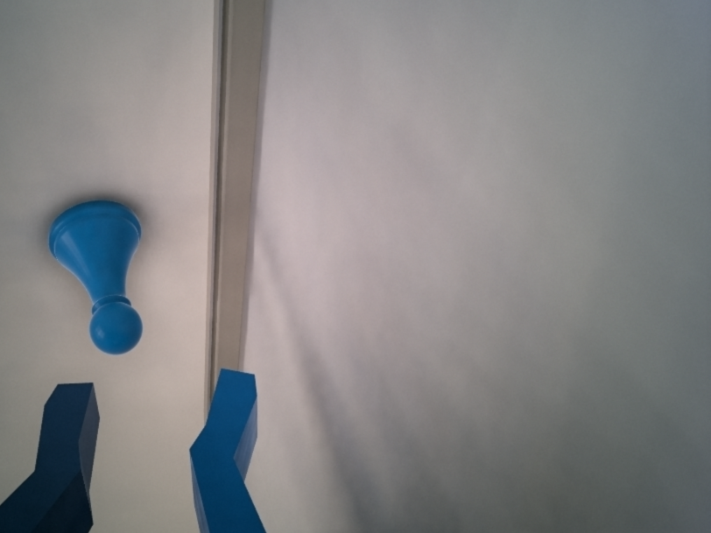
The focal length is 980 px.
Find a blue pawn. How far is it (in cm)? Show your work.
Location: (93, 243)
Edge pixels: (94, 200), (96, 346)
Size in pixels = √((96 - 94)² + (346 - 200)²) = 146 px
Real size ≈ 2.3 cm
Depth = focal length · real size / size in pixels = 980 · 2.3 / 146 = 15.4 cm
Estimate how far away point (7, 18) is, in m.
0.121
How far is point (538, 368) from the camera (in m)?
0.075
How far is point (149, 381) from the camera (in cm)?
19.3
